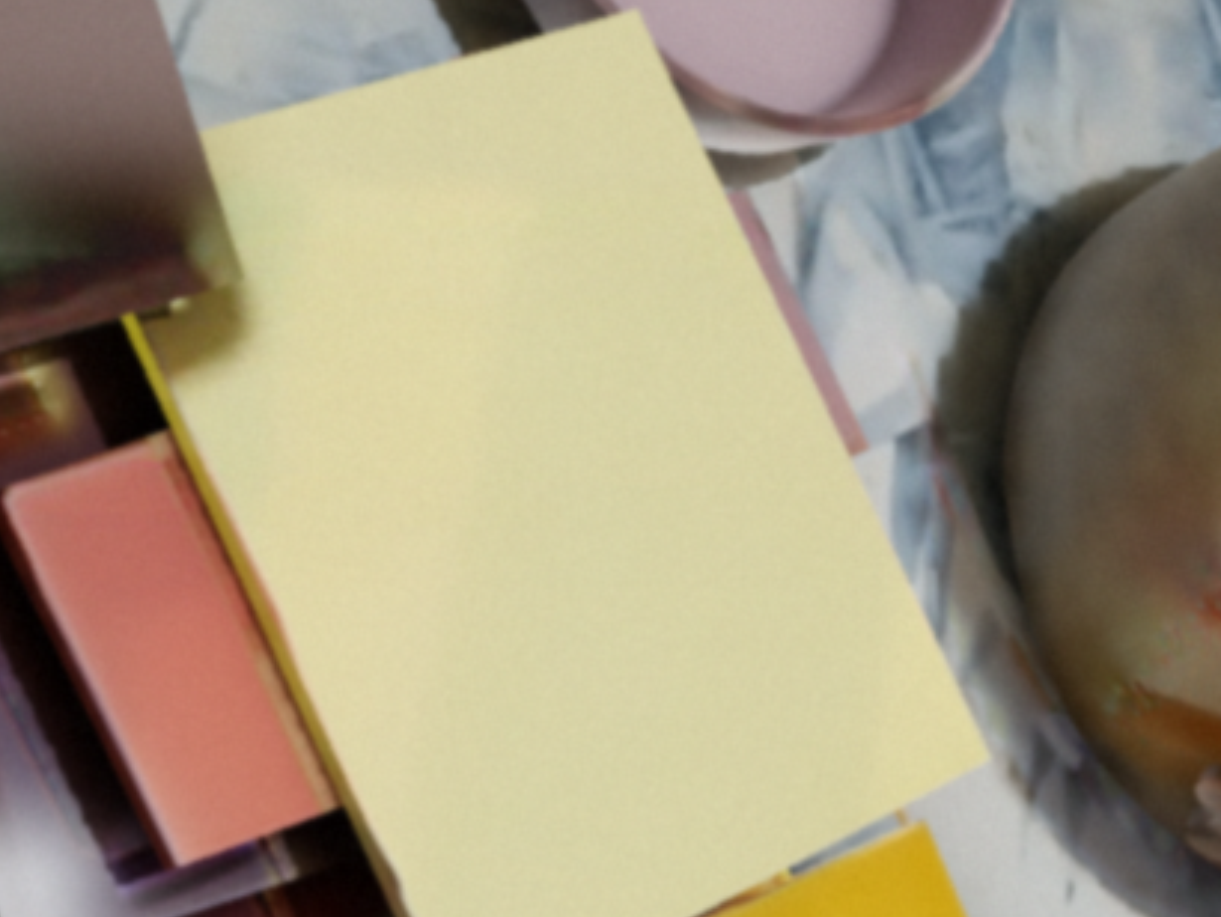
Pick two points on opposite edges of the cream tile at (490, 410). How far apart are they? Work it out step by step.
True size ≈ 14.5 cm
Edges: (340, 92), (723, 902)
Apparent size = √((723 - 340)² + (902 - 92)²) = 896 px
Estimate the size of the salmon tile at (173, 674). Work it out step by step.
True size ≈ 6.3 cm
Edges: (76, 461), (249, 839)
Apparent size = √((249 - 76)² + (839 - 461)²) = 416 px
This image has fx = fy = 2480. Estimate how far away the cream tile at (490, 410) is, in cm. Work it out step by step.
Depth = focal length · true size / apparent size = 2480 · 14.5 / 896 = 40.1 cm
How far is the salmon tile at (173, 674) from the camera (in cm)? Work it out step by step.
Depth = focal length · true size / apparent size = 2480 · 6.3 / 416 = 37.6 cm
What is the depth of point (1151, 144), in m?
0.536
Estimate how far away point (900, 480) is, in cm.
49.3
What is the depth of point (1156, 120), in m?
0.538
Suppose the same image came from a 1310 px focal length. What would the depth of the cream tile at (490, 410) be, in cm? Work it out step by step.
Depth = focal length · true size / apparent size = 1310 · 14.5 / 896 = 21.2 cm
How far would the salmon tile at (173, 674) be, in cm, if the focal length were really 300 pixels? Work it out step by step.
Depth = focal length · true size / apparent size = 300 · 6.3 / 416 = 4.5 cm
